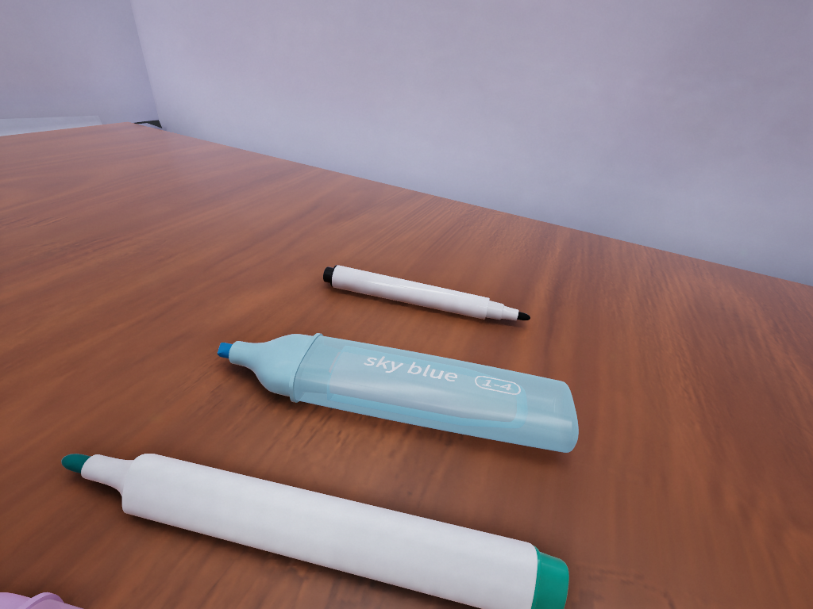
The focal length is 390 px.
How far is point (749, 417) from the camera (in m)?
0.129
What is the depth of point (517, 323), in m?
0.162
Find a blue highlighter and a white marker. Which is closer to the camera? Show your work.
Blue highlighter: pixel (425, 400), depth ≈ 10.6 cm
White marker: pixel (365, 544), depth ≈ 7.7 cm
Comparison: 7.7 < 10.6
Answer: white marker
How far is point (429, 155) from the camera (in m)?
0.347
